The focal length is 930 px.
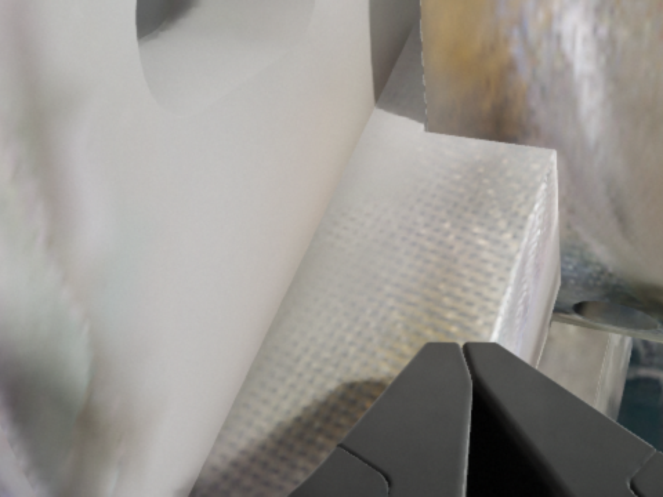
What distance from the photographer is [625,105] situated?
13.1 centimetres

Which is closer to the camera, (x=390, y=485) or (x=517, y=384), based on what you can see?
(x=390, y=485)

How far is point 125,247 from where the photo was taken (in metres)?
0.097

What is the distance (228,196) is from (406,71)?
0.055 meters

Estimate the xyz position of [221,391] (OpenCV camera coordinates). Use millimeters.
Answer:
(-14, 19, 122)

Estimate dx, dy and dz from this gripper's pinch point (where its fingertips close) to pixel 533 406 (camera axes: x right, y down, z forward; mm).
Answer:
(4, -2, -26)

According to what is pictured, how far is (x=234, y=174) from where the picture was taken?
0.115 metres

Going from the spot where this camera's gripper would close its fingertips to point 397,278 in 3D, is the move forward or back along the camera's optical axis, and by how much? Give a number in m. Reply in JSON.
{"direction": "forward", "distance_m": 0.020}

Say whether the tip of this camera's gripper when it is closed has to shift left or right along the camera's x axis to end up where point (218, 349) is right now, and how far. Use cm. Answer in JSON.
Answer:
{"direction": "left", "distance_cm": 2.9}

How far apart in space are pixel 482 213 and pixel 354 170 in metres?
0.022

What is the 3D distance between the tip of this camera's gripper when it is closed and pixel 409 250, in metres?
0.028

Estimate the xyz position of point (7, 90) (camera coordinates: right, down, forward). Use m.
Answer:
(-0.027, -0.013, 0.078)

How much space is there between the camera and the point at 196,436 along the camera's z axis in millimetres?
118

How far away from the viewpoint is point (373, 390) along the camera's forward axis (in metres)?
0.122

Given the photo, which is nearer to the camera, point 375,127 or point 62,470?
point 62,470

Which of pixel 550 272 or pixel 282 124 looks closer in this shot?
pixel 282 124

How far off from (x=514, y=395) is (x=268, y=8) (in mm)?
67

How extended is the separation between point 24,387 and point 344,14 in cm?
7.4

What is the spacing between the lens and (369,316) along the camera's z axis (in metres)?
0.129

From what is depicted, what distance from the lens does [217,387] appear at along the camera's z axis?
12.0 centimetres

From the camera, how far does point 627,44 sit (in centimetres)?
12.6

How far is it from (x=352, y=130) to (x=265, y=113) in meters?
0.030

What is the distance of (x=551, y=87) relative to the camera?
5.30 inches

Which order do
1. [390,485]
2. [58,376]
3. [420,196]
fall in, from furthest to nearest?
[420,196] → [58,376] → [390,485]

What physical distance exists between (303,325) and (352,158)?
3.1 cm

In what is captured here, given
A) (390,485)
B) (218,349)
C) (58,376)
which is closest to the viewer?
(390,485)

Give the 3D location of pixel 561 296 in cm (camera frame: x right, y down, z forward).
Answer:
(4.4, 0.9, 17.7)
